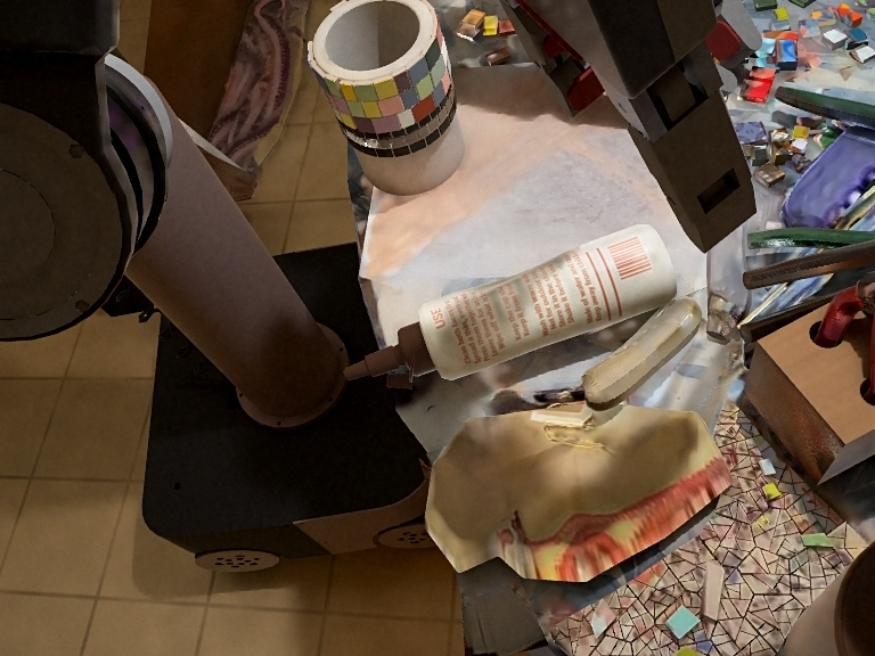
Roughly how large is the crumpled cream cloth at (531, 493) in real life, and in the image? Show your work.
Real size ≈ 19.7 cm
Edge pixels: (428, 493), (721, 493)
Size in the image = 721 - 428 = 293 px
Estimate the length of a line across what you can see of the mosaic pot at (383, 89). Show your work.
Real size ≈ 10.0 cm
Edge pixels: (331, 109), (452, 79)
Size in the image = sqrt((452 - 331)^2 + (109 - 79)^2) = 125 px
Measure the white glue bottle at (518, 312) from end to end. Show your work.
Real size ≈ 18.4 cm
Edge pixels: (427, 346), (669, 257)
Size in the image = sqrt((669 - 427)^2 + (346 - 257)^2) = 258 px
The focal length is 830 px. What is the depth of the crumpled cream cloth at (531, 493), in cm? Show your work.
Depth = focal length * real size / size in the image = 830 * 19.7 / 293 = 55.8 cm
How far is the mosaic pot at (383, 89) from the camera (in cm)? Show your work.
Depth = focal length * real size / size in the image = 830 * 10.0 / 125 = 66.4 cm
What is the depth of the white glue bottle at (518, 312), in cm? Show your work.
Depth = focal length * real size / size in the image = 830 * 18.4 / 258 = 59.2 cm
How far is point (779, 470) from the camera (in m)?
0.558
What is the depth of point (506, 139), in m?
0.751
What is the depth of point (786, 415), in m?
0.539
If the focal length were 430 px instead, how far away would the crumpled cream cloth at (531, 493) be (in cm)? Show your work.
Depth = focal length * real size / size in the image = 430 * 19.7 / 293 = 28.9 cm
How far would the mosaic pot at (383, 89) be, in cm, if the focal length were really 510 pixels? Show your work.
Depth = focal length * real size / size in the image = 510 * 10.0 / 125 = 40.8 cm
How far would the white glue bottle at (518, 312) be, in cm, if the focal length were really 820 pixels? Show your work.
Depth = focal length * real size / size in the image = 820 * 18.4 / 258 = 58.5 cm
